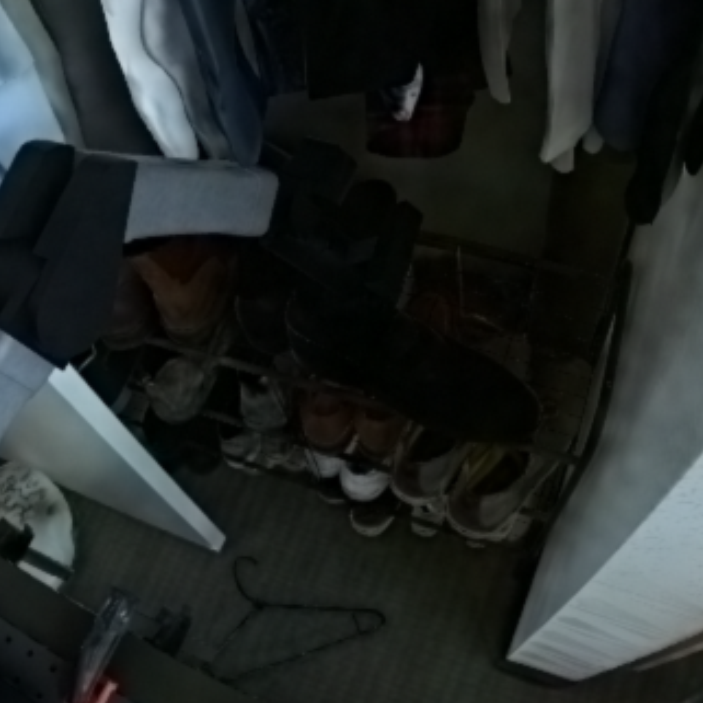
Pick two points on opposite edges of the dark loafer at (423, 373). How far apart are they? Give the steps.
Physical span ≈ 31.2 cm
Edge pixels: (287, 308), (538, 428)
Apparent span = √((538 − 287)² + (428 − 308)²) = 278 px
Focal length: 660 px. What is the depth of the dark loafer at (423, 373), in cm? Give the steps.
Depth = focal length × physical span ÷ apparent span = 660 × 31.2 ÷ 278 = 74.1 cm
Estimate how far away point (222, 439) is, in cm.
119.5
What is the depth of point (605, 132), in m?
0.412
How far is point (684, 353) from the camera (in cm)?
36.7
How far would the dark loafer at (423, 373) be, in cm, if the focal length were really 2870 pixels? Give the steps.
Depth = focal length × physical span ÷ apparent span = 2870 × 31.2 ÷ 278 = 322.1 cm
